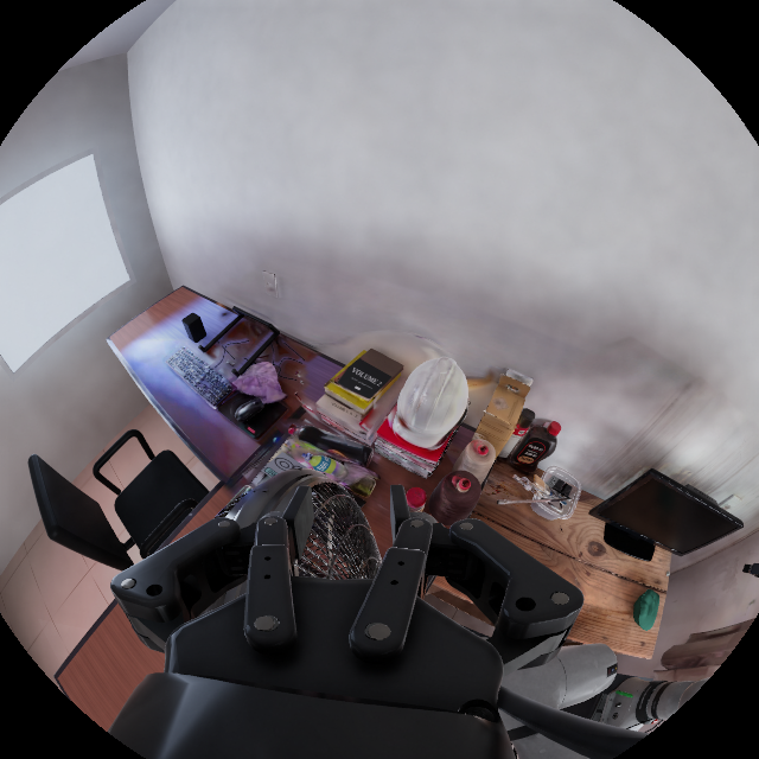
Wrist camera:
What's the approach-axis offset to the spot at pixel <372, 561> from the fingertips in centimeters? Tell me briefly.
18.7 cm.

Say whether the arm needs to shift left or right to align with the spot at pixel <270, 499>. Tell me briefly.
Left, as far as I can tell.

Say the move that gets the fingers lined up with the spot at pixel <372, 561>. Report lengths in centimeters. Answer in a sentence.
Shift it 1.0 cm right and 19.2 cm down.

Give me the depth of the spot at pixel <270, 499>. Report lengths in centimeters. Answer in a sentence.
The depth is 26.3 cm.

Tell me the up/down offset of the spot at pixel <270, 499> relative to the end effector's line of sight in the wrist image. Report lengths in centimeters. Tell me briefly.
Looks like 5.8 cm down.

